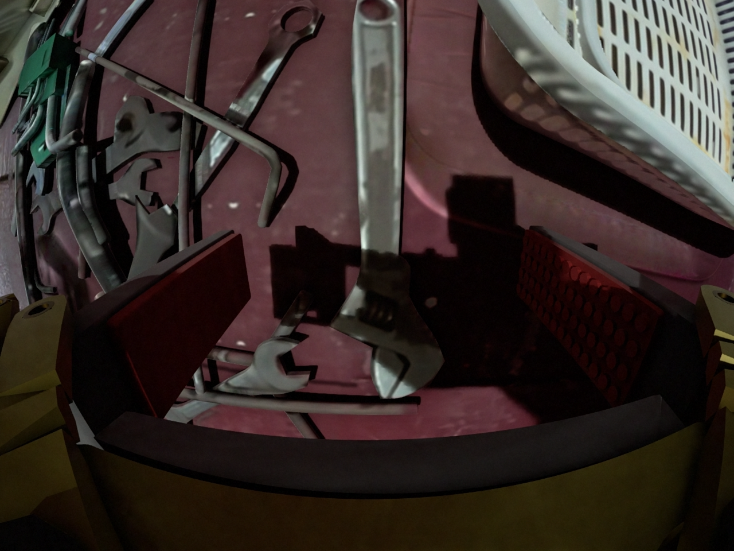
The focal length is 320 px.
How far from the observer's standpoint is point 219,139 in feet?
0.419

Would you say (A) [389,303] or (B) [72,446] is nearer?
(B) [72,446]

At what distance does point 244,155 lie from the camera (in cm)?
13.4

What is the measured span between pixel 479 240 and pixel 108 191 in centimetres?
19.7

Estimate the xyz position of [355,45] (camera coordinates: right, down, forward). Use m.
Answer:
(-0.005, -0.099, 0.115)

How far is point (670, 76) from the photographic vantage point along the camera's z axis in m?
0.107

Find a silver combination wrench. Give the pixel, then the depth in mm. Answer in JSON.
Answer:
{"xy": [277, 55], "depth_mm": 118}

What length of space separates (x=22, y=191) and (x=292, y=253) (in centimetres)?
21.6

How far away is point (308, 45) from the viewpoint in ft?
0.398

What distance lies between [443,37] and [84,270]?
0.773ft

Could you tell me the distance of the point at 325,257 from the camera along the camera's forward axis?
14.4 cm

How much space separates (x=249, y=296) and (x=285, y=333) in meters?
0.054

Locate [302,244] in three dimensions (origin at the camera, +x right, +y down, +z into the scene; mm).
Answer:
(-29, -14, 143)

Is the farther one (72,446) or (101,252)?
(101,252)

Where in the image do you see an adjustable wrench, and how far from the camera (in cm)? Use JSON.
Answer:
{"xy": [391, 310], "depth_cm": 14.1}

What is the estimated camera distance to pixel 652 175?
0.093 m

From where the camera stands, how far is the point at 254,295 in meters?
0.149

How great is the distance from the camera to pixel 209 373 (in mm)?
160

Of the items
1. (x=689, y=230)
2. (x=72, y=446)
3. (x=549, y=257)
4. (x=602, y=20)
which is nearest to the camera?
(x=72, y=446)
